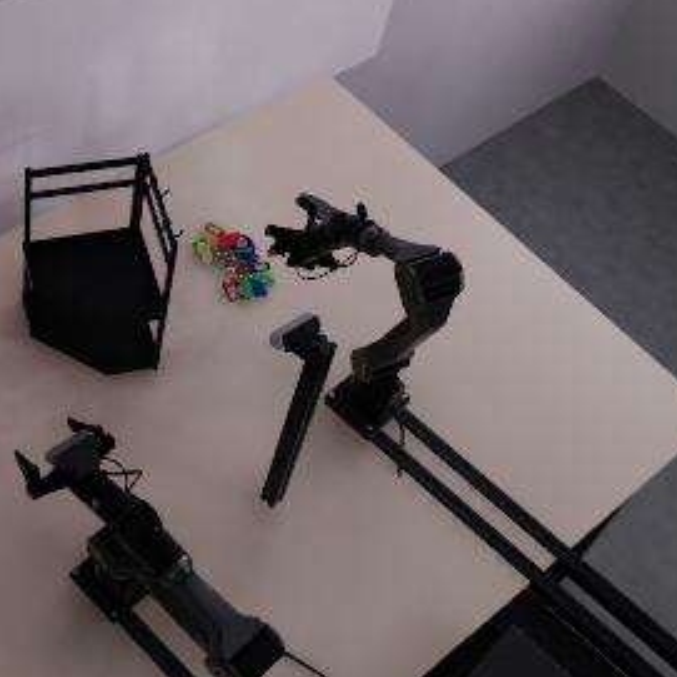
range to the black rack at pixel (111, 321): 2.16 m
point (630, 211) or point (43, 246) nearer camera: Point (43, 246)
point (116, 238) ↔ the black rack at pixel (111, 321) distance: 0.20 m
